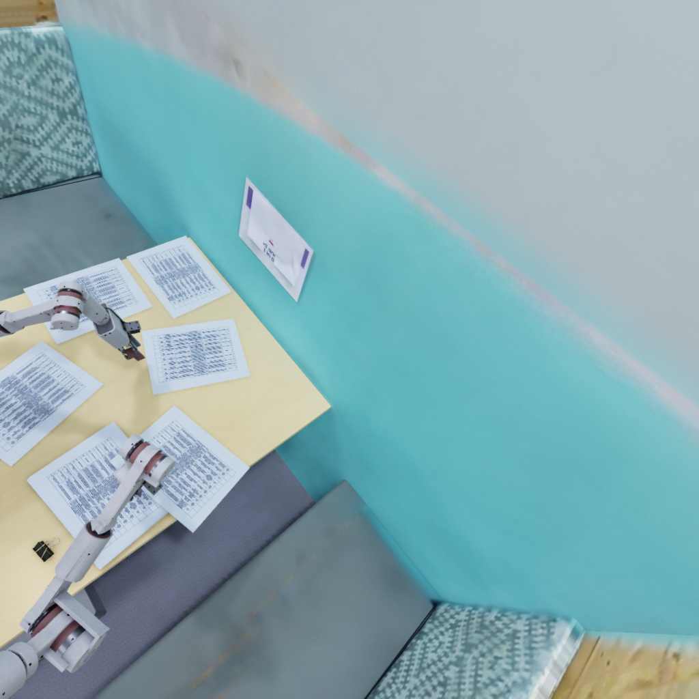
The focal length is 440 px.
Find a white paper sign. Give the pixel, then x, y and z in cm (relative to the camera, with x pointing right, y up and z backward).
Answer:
(264, 237), at (-23.4, 30.8, -121.3)

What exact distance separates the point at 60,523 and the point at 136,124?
123.4cm

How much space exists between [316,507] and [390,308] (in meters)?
0.86

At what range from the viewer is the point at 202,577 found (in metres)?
1.70

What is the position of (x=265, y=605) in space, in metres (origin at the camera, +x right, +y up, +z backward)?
(-0.253, -0.776, -1.333)

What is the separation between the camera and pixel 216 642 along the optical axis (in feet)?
4.11

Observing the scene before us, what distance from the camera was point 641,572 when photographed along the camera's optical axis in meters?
0.82

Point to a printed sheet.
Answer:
(182, 286)

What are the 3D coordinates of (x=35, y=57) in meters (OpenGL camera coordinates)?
(-1.085, 1.007, -1.519)

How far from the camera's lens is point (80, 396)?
1.19 metres

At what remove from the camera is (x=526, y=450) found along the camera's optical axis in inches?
34.85

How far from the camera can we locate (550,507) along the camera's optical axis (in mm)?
913

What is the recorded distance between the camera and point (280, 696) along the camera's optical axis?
123.6cm

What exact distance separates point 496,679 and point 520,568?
249 millimetres

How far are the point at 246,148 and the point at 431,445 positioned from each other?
871 mm

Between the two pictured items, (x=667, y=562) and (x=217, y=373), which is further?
(x=217, y=373)

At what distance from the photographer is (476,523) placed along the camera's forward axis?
113.8 cm

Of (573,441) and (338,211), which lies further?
(338,211)

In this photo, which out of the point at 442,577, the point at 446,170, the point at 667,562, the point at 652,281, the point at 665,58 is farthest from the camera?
the point at 442,577
